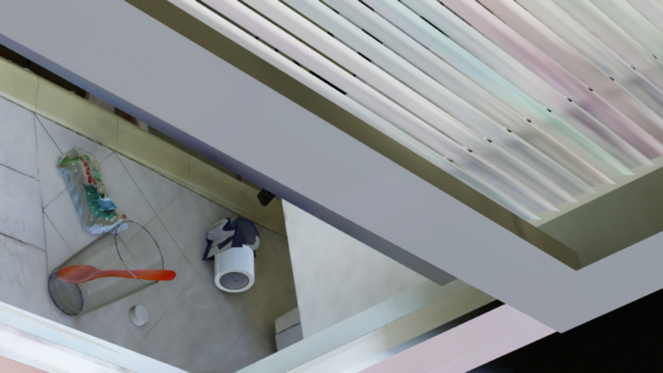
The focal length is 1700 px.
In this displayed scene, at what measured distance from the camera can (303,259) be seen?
1.96 meters

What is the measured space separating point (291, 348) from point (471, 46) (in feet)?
1.72

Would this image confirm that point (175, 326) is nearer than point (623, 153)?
No

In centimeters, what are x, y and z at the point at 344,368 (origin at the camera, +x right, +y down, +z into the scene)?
(1.3, 18.2, 170.1)

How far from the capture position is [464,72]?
56.09 inches

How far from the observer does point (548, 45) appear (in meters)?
1.41

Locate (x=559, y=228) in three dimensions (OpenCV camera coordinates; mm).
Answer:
(221, 41, 1649)

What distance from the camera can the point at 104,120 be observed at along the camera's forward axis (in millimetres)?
2393

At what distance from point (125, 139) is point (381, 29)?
1.12m

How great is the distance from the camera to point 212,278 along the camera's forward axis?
2.45m

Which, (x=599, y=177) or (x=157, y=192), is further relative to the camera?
(x=157, y=192)

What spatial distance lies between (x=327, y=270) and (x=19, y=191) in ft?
1.56

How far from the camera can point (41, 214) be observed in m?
2.20

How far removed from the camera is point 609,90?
148.4 cm

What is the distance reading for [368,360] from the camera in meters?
1.69

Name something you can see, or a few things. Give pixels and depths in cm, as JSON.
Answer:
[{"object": "white tape roll", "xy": [230, 260], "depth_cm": 243.1}, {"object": "orange spoon", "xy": [144, 275], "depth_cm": 211.0}, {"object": "window blind", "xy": [448, 79], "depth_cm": 142.9}, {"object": "clear drinking glass", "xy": [81, 280], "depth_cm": 210.3}]

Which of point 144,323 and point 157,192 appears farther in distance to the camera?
point 157,192

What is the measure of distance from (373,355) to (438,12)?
1.507ft
